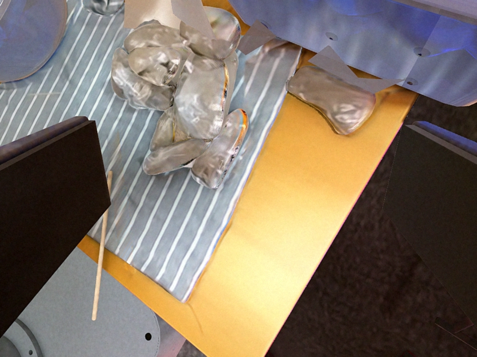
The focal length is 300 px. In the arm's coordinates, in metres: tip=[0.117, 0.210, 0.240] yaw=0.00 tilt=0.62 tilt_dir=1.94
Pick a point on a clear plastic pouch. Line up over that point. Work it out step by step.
Clear plastic pouch: pixel (340, 83)
Spot straight below the gripper: (299, 205)
Error right in the image ≈ 0.041 m
Error up in the image ≈ 0.119 m
Image right, in the arm's axes = (cos(yaw), sin(yaw)) = (cos(0.00), sin(0.00)) = (1.000, 0.000)
Image up, in the arm's axes = (-sin(yaw), cos(yaw)) = (0.000, 1.000)
Move = error right × image right + error up × image up = 0.041 × (1.000, 0.000) + 0.119 × (0.000, 1.000) = (0.041, 0.119) m
Target = tip + move = (0.117, 0.210) + (0.041, 0.119) = (0.158, 0.329) m
Distance to move = √(0.041² + 0.119²) = 0.126 m
Lined up to begin with (within 0.02 m)? 0.126 ≥ 0.02, so no
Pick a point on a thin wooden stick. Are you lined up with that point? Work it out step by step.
Thin wooden stick: pixel (105, 221)
Spot straight below the gripper: (299, 205)
Error right in the image ≈ -0.222 m
Error up in the image ≈ -0.020 m
Image right, in the arm's axes = (cos(yaw), sin(yaw)) = (cos(0.00), sin(0.00)) = (1.000, 0.000)
Image up, in the arm's axes = (-sin(yaw), cos(yaw)) = (0.000, 1.000)
Move = error right × image right + error up × image up = -0.222 × (1.000, 0.000) + (-0.020) × (0.000, 1.000) = (-0.222, -0.020) m
Target = tip + move = (0.117, 0.210) + (-0.222, -0.020) = (-0.105, 0.190) m
Distance to move = √((-0.222)² + (-0.020)²) = 0.223 m
Lined up (within 0.02 m)? 0.223 ≥ 0.02, so no
